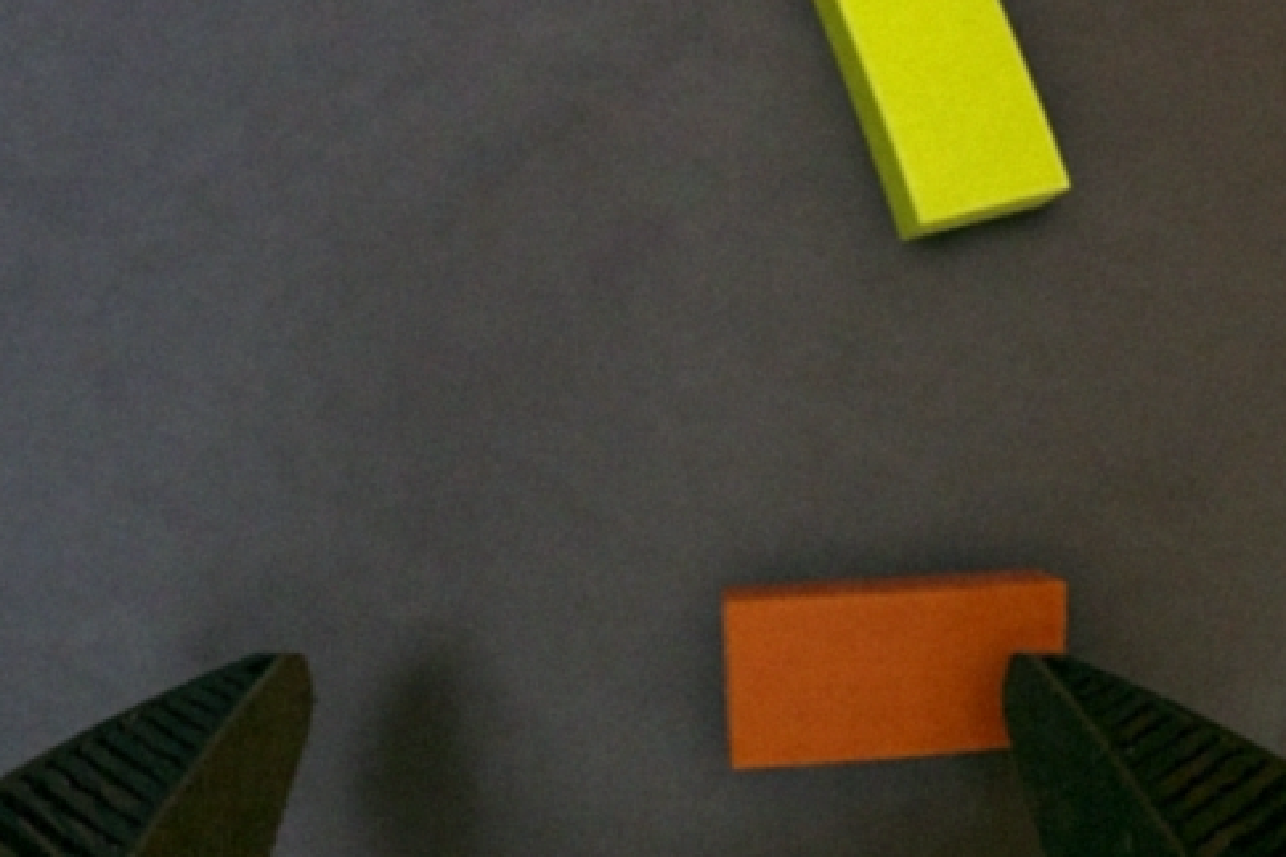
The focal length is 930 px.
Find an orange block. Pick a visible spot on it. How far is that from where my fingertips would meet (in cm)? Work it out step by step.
Where the fingertips would meet: pixel (658, 595), depth ≈ 13.4 cm
Orange block: pixel (913, 691), depth ≈ 14.6 cm
Forward = object depth − fingertip depth = 14.6 − 13.4 = 1.2 cm
Right of the fingertips ≈ 4.2 cm
Down from the fingertips ≈ 1.7 cm
Distance = √(forward² + right² + down²) = √(1.2² + 4.2² + 1.7²) = 4.7 cm
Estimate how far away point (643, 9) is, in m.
0.15
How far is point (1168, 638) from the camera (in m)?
0.16
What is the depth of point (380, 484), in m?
0.16
